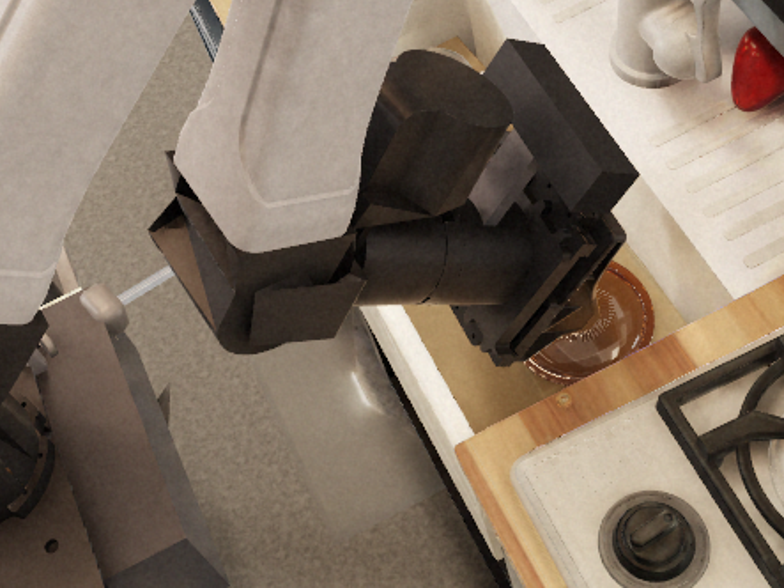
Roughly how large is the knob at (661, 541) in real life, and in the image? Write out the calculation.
Physical span ≈ 3.6 cm
Edges: (612, 541), (695, 541)
Apparent span = 695 − 612 = 83 px
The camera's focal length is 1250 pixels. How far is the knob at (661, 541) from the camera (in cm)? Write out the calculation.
Distance = focal length × physical span ÷ apparent span = 1250 × 3.6 ÷ 83 = 54.2 cm
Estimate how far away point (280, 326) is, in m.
0.522
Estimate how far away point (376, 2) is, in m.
0.442
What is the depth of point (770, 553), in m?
0.539
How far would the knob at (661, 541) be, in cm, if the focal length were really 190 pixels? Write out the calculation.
Distance = focal length × physical span ÷ apparent span = 190 × 3.6 ÷ 83 = 8.2 cm
